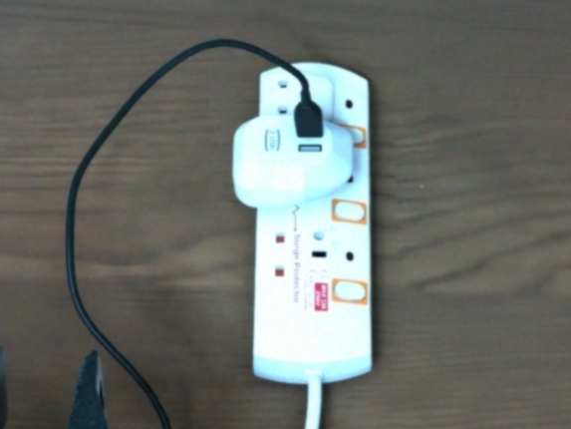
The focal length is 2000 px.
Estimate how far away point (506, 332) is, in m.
1.134
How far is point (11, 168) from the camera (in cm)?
119.1
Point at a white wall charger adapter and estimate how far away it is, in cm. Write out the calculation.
Pixel: (267, 160)
Endpoints: (233, 161), (352, 161)
Size in pixels = 352 - 233 = 119 px
Real size ≈ 6.8 cm
Depth = focal length × real size / size in pixels = 2000 × 6.8 / 119 = 114.3 cm
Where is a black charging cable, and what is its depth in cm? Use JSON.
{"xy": [229, 42], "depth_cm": 106.8}
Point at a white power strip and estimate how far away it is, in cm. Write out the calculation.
Pixel: (296, 251)
Endpoints: (257, 223), (370, 223)
Size in pixels = 370 - 257 = 113 px
Real size ≈ 6.5 cm
Depth = focal length × real size / size in pixels = 2000 × 6.5 / 113 = 115.0 cm
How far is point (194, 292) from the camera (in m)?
1.145
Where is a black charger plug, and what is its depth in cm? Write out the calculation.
Pixel: (308, 119)
Endpoints: (293, 114), (322, 114)
Size in pixels = 322 - 293 = 29 px
Real size ≈ 1.6 cm
Depth = focal length × real size / size in pixels = 2000 × 1.6 / 29 = 110.3 cm
